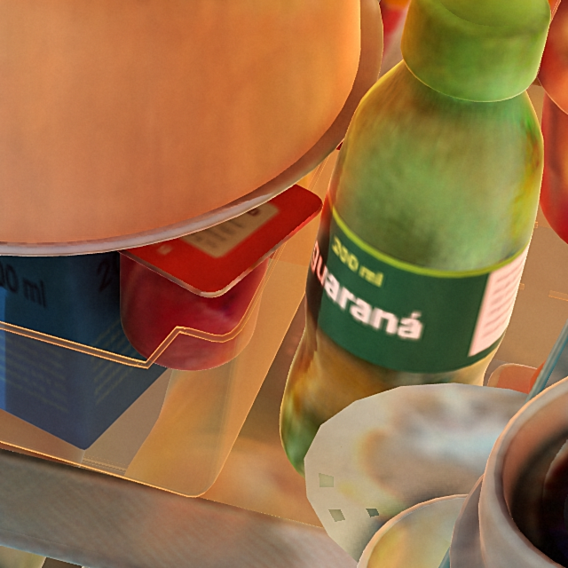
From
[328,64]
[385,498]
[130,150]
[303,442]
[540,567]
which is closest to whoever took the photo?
[540,567]

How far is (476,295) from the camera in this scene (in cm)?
53.2

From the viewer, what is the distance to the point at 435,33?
0.49 metres

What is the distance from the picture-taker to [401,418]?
275 millimetres

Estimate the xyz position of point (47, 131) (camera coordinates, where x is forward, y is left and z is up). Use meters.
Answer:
(0.487, 0.052, 0.034)

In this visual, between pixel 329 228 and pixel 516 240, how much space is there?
4.6 centimetres

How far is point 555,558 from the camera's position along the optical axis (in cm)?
15.9

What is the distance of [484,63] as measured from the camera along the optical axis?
1.621 ft

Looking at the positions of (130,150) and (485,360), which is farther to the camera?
(485,360)

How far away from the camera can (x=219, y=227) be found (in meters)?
0.55

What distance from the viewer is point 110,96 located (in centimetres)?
48.5

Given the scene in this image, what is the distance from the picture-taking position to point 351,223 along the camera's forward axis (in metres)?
0.53

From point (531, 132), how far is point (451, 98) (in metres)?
0.03

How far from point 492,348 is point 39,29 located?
0.15 meters

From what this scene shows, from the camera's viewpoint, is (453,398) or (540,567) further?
(453,398)

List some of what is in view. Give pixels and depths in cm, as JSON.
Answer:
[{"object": "plate", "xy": [311, 156], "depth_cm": 53.2}]

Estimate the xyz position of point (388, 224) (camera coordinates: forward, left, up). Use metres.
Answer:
(0.520, -0.025, 0.014)

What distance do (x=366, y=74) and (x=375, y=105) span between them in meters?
0.04
